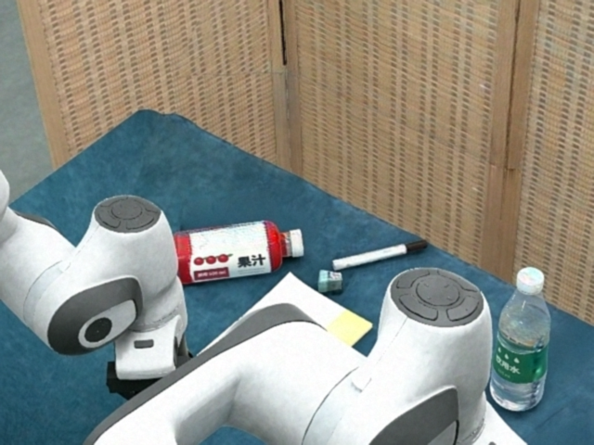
Need depth of the white marker near [371, 256] from the camera. Answer in a sentence. -> By my estimate, the white marker near [371, 256] is 1.84 metres from the camera.
depth of the clear water bottle near [518, 338]
Answer in a sentence. -> The z-distance from the camera to the clear water bottle near [518, 338] is 1.55 metres.
What's the distance to the spot at pixel [580, 152] from the camera position? Answer in a sentence. -> Seen from the camera, the spot at pixel [580, 152] lies at a depth of 2.07 metres.
How far is the clear water bottle near [518, 338] located from the white marker near [371, 256]? Answer in a sentence. -> The clear water bottle near [518, 338] and the white marker near [371, 256] sit about 0.35 metres from each other.
does the camera sit more than 3 metres from the spot at pixel [219, 284]
(yes/no) -> no
what depth is the spot at pixel [213, 263] at
Answer in a sentence. -> The spot at pixel [213, 263] is at a depth of 1.81 metres.
I want the one farther from the camera, the spot at pixel [94, 177] or the spot at pixel [180, 357]. Answer in a sentence. -> In this photo, of the spot at pixel [94, 177] and the spot at pixel [180, 357], the more distant one is the spot at pixel [94, 177].
